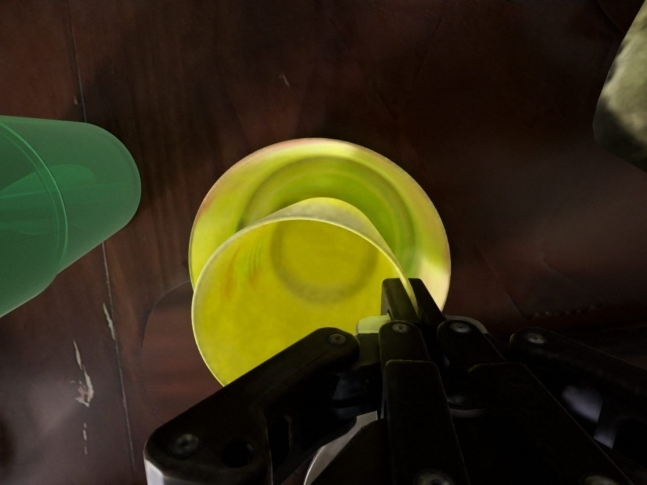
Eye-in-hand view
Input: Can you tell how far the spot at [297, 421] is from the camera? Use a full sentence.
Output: Seen from the camera, the spot at [297, 421] lies at a depth of 10.5 cm.
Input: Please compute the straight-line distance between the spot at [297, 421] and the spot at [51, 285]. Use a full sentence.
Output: The real-world distance between the spot at [297, 421] and the spot at [51, 285] is approximately 23.6 cm.
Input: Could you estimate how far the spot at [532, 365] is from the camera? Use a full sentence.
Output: The distance from the camera to the spot at [532, 365] is 11.4 cm.
